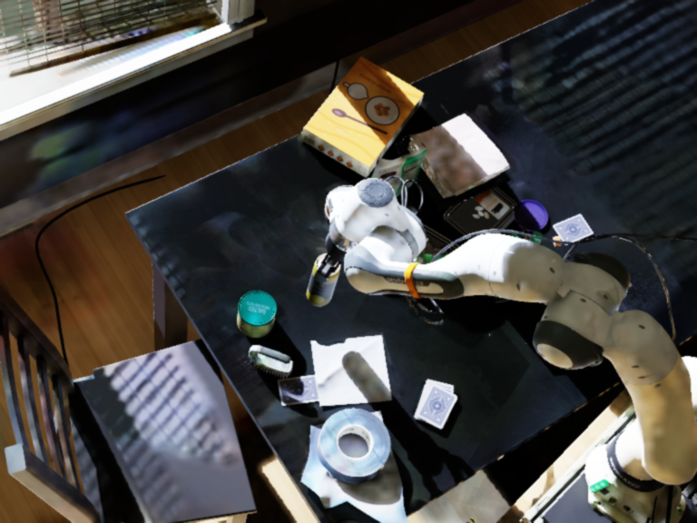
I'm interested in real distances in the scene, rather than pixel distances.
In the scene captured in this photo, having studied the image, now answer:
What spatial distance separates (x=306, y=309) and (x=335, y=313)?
0.068m

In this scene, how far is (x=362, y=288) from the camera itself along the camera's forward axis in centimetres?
204.9

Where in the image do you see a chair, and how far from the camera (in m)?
(142, 423), 2.636 m

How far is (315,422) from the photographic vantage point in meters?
2.392

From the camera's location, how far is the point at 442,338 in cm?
253.7

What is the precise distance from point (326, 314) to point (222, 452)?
1.427ft

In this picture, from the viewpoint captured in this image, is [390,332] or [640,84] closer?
[390,332]

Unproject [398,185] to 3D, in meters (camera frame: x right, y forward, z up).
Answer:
(0.122, 2.639, 0.183)

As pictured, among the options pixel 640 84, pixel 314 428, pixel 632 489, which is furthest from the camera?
pixel 640 84

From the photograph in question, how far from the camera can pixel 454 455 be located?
2401mm

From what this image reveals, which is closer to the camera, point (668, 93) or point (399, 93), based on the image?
point (399, 93)

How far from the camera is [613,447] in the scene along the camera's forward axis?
2204 millimetres

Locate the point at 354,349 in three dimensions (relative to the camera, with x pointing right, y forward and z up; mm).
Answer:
(13, 2488, -200)

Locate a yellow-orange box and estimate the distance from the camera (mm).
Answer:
(372, 115), 2761 mm

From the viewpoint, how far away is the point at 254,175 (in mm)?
2681

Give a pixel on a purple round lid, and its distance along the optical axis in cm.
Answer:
(530, 220), 272.4 cm

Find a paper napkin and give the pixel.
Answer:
(363, 366)

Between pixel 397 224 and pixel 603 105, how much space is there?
1.125 m

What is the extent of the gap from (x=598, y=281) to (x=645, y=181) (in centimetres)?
106.0

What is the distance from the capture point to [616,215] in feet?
9.112

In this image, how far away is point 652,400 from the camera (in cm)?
191.6
